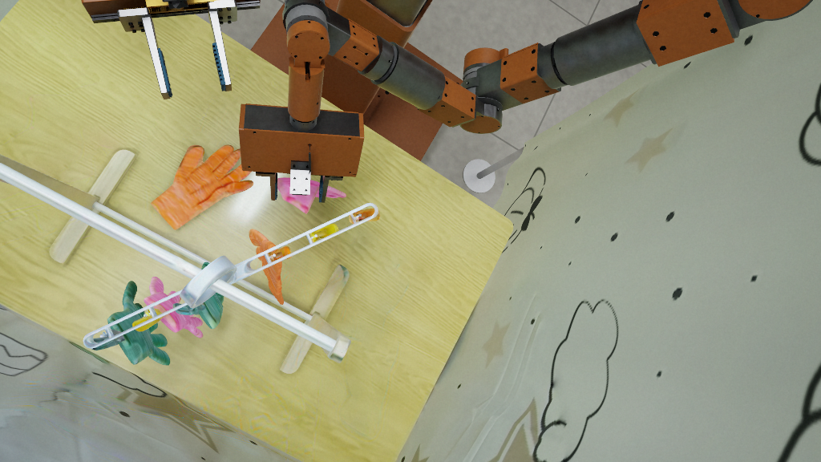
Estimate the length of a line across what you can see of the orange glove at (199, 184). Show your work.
Physical size ≈ 9.9 cm
Endpoints: (184, 156), (211, 205)
Apparent size = √((211 - 184)² + (205 - 156)²) = 56 px
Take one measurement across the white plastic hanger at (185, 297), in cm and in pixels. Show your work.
Physical size ≈ 35.8 cm
Endpoints: (90, 348), (358, 206)
Apparent size = √((358 - 90)² + (348 - 206)²) = 303 px
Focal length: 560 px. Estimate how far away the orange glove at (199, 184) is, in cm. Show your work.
Depth = focal length × physical size / apparent size = 560 × 9.9 / 56 = 99.0 cm
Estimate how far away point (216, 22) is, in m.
0.539
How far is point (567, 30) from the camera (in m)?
2.155
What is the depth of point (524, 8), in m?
2.115
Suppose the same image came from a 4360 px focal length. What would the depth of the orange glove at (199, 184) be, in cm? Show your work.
Depth = focal length × physical size / apparent size = 4360 × 9.9 / 56 = 770.8 cm
